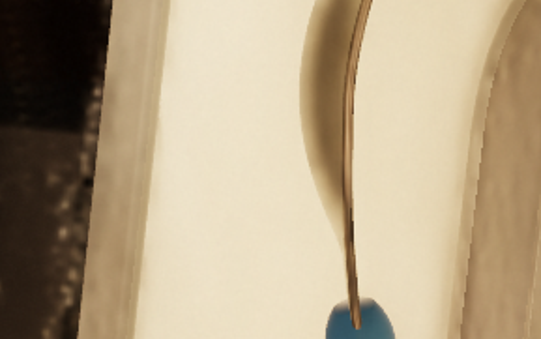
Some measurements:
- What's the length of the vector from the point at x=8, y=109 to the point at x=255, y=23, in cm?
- 3.9 cm
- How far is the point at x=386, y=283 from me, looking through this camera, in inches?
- 8.2 in
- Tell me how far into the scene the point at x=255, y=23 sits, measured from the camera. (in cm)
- 20.6 cm
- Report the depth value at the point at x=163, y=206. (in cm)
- 20.8 cm
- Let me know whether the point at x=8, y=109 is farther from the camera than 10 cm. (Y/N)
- Y
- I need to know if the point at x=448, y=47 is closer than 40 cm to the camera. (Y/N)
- Y
